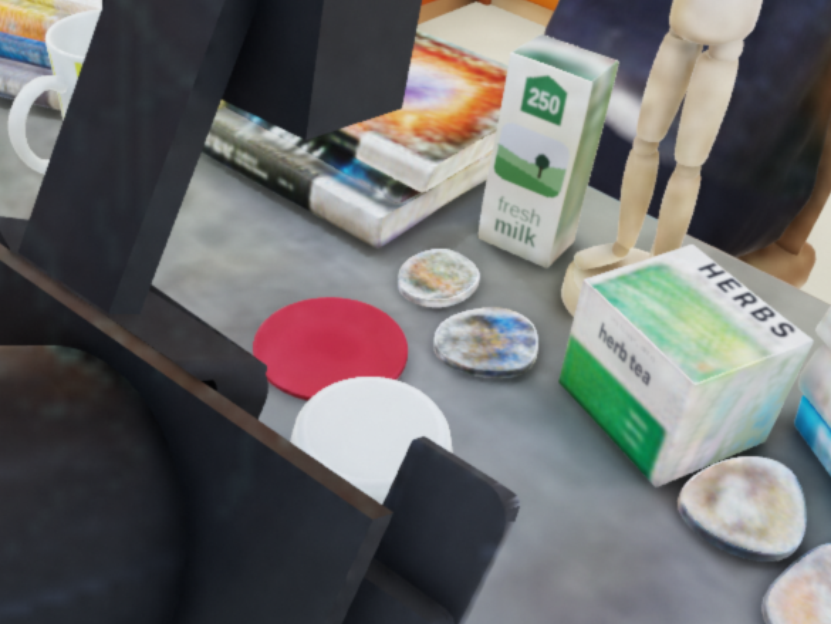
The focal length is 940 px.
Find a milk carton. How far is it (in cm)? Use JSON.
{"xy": [556, 154], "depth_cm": 55.7}
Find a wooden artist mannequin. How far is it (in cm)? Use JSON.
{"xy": [719, 10], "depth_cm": 44.4}
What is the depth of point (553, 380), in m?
0.53
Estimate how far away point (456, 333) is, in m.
0.54
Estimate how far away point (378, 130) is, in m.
0.63
